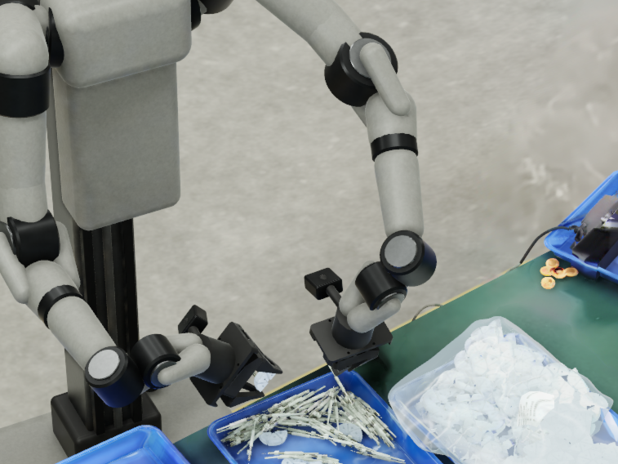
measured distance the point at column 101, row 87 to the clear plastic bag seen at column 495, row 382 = 70 cm
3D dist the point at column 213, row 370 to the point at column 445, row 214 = 177 cm
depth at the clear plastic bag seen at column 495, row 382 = 315 cm
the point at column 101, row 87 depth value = 316 cm
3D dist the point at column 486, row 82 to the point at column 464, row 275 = 68 cm
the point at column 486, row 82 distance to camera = 502 cm
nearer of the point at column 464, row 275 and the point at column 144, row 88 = The point at column 144, row 88
